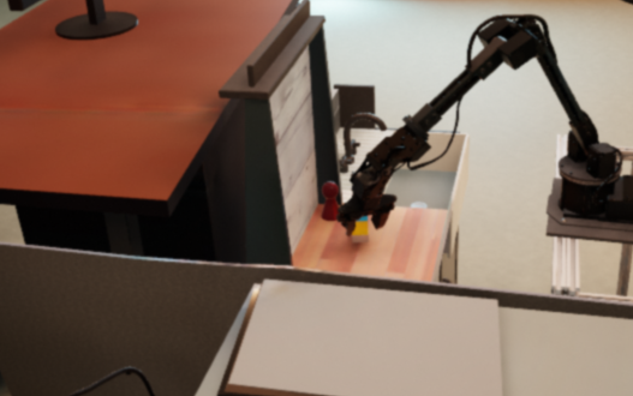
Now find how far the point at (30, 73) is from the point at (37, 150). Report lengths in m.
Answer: 0.42
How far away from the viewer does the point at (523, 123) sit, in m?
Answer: 3.32
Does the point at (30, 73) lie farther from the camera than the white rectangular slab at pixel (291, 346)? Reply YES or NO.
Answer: YES.
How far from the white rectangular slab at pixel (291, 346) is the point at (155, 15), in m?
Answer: 1.42
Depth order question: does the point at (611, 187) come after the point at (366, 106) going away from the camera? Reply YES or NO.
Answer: NO.
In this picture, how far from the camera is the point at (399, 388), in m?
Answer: 1.00
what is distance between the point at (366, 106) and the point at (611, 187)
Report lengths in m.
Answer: 0.66
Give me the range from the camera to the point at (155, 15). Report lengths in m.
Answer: 2.30
